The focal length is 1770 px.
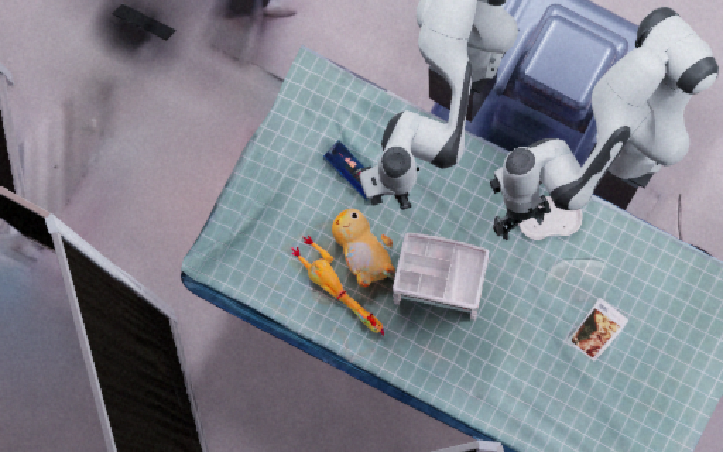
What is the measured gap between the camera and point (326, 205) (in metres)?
4.674

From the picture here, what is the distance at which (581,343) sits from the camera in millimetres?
4580

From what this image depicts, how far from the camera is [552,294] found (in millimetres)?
4605

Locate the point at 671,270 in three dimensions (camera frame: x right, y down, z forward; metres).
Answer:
(0.806, 0.116, 4.606)

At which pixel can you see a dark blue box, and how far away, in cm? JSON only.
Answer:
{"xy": [348, 160], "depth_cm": 465.9}

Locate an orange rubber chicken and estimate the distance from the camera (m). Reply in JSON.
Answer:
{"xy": [321, 276], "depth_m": 4.590}

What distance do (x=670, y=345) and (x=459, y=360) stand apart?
1.785 feet

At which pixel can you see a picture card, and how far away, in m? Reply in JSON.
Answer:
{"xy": [599, 324], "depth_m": 4.587}

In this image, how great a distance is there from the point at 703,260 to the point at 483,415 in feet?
2.302

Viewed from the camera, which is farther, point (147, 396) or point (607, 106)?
point (147, 396)

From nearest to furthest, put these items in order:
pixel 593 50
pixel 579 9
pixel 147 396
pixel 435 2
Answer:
1. pixel 435 2
2. pixel 147 396
3. pixel 593 50
4. pixel 579 9

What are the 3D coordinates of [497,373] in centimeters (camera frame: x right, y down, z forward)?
(35.2, 38.1, 457.9)

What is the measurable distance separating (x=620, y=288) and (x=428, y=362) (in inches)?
21.04

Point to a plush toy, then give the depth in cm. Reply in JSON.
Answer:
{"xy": [374, 256], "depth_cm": 455.2}

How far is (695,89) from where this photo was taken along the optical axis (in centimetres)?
399.7

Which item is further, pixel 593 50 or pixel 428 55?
pixel 593 50

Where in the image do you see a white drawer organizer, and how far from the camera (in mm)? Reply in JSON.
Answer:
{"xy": [435, 277], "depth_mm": 4409}

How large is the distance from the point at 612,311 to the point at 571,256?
0.584 ft

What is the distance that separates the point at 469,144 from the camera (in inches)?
184.39

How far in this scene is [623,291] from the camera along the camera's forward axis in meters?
4.601

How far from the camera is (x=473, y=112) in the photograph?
194.82 inches

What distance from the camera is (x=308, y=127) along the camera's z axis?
4713 mm
